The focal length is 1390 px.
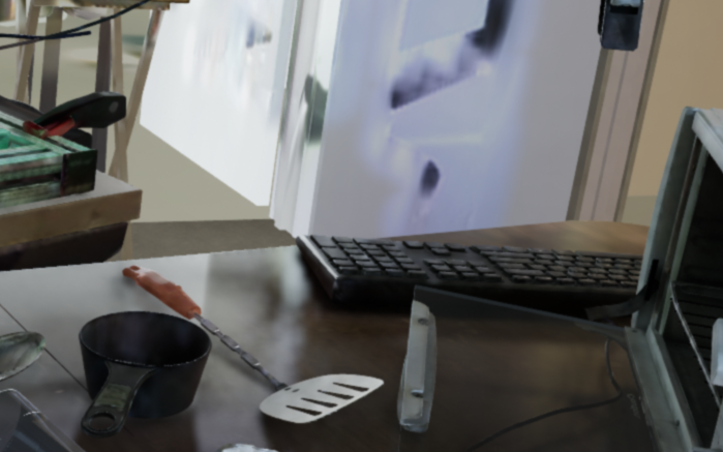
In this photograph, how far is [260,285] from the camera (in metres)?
1.098

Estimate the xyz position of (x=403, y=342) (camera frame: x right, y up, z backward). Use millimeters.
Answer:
(32, -87, -1031)

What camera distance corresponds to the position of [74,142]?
4.340ft

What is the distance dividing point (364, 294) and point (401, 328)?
0.044 metres

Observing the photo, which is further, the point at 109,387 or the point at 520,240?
the point at 520,240

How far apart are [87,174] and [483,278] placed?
0.386 metres

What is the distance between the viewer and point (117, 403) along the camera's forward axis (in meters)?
0.782

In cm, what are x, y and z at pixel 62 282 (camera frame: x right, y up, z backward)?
(-22.5, -4.3, -104.4)

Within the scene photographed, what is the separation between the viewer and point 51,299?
1010 mm

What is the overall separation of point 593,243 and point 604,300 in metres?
0.209

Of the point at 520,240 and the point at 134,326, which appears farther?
the point at 520,240

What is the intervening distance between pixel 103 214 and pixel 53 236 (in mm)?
59

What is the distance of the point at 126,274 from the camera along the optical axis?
1.069m

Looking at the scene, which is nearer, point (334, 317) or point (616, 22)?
point (616, 22)

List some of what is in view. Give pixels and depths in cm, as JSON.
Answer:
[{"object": "orange-handled slotted spatula", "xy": [289, 399], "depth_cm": 88.5}, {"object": "black cup", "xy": [137, 385], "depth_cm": 80.5}]

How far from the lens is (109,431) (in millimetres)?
753

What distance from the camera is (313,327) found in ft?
3.391

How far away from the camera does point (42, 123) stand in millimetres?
1290
